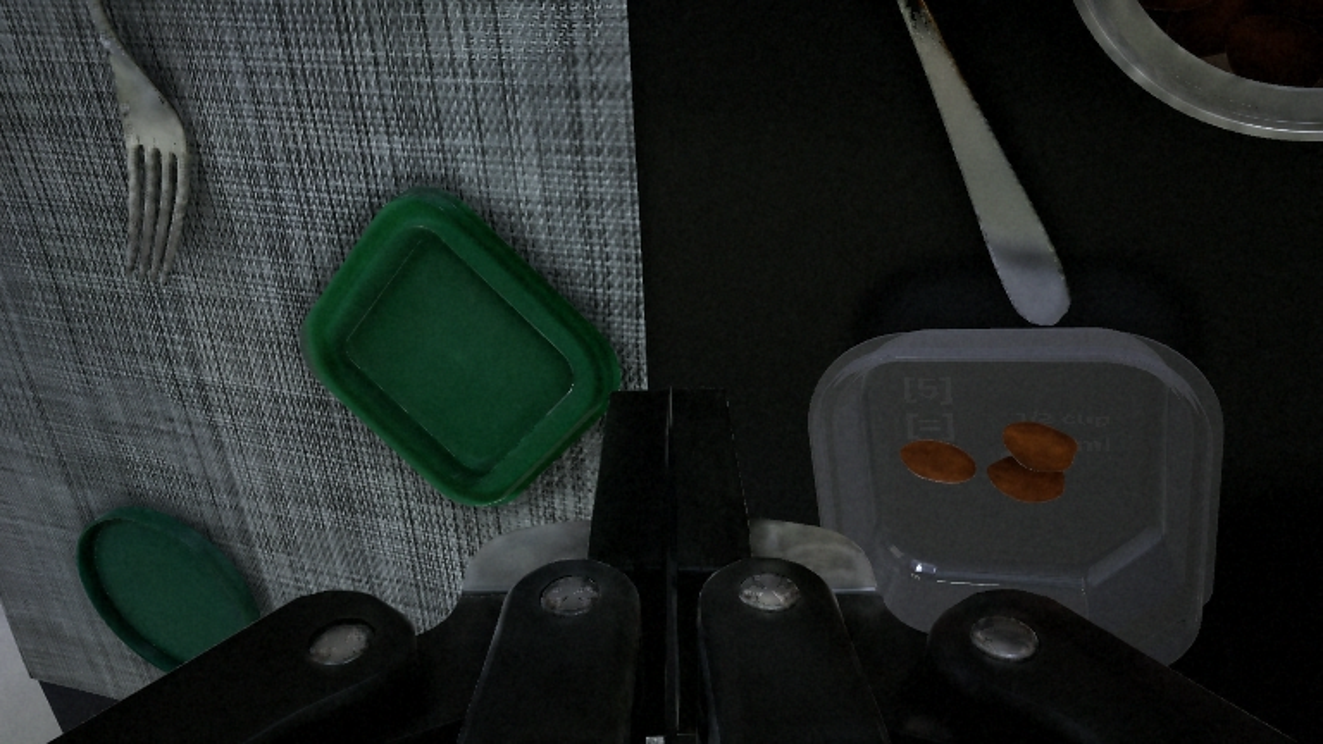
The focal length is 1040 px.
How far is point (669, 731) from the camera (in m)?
0.371
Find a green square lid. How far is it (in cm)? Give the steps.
Position in the image: (490, 396)
Edge pixels: (350, 252), (561, 453)
Apparent span = √((561 - 350)² + (453 - 252)²) = 291 px
True span ≈ 8.8 cm
Depth = focal length × true span / apparent span = 1040 × 8.8 / 291 = 31.5 cm
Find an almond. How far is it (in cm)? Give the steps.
Position in the image: (1043, 446)
Edge pixels: (1002, 435), (1072, 458)
Apparent span = √((1072 - 1002)² + (458 - 435)²) = 74 px
True span ≈ 1.8 cm
Depth = focal length × true span / apparent span = 1040 × 1.8 / 74 = 25.3 cm
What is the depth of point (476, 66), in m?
0.275
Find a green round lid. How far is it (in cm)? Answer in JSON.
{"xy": [140, 579], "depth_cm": 43.5}
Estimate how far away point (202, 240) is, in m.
0.338
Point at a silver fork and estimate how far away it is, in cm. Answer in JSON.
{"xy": [154, 124], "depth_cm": 31.9}
